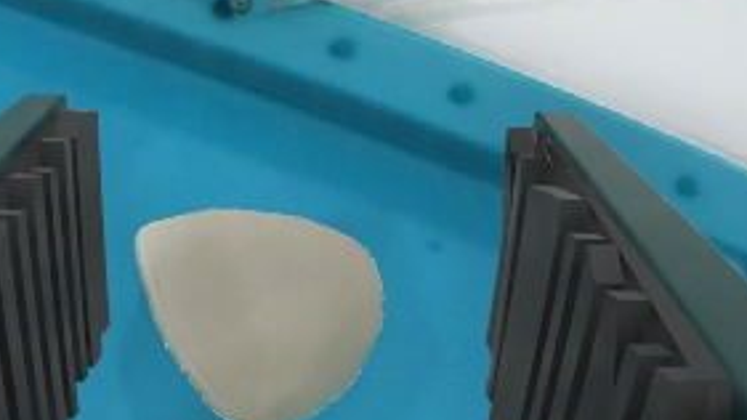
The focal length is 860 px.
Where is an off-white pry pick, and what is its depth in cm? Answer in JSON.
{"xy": [272, 346], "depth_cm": 9.9}
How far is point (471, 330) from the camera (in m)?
0.100
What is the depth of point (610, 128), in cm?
9.6
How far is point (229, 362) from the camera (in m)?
0.099
